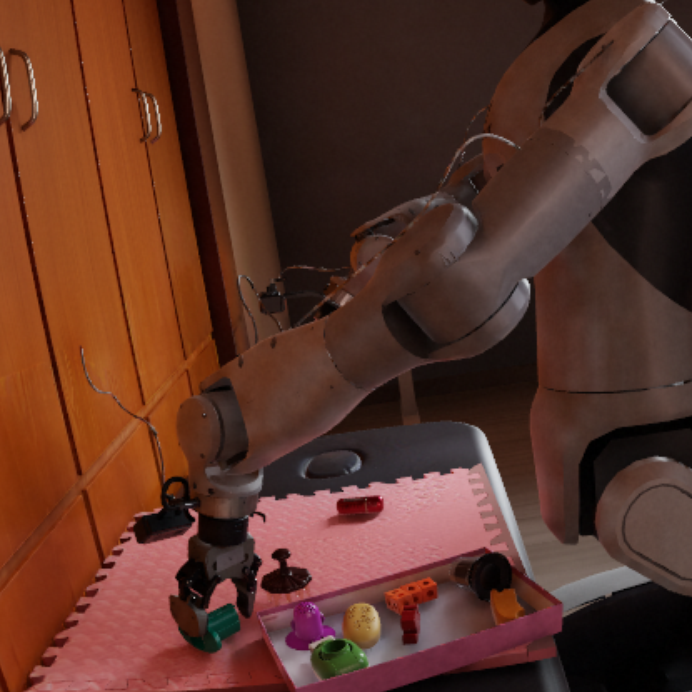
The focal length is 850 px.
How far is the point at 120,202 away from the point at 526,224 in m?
1.104

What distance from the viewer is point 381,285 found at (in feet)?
2.370

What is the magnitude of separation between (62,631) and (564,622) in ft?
2.425

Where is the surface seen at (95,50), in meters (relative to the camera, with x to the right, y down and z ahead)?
(-0.487, -0.581, 1.549)

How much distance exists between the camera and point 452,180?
148.2cm

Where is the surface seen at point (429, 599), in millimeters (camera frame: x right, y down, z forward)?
(100, 301, 977)

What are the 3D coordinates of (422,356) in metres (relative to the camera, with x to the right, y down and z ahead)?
(0.067, 0.009, 0.743)

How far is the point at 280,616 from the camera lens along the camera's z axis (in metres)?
0.960

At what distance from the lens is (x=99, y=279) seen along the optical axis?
1419 millimetres

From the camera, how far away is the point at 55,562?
1056 mm

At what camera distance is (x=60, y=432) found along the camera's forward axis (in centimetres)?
115.1

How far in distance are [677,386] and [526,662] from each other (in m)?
0.355

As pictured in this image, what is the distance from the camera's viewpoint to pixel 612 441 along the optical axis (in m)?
0.957

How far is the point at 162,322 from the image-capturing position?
180.5cm

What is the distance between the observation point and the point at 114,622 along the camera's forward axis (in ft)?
3.360
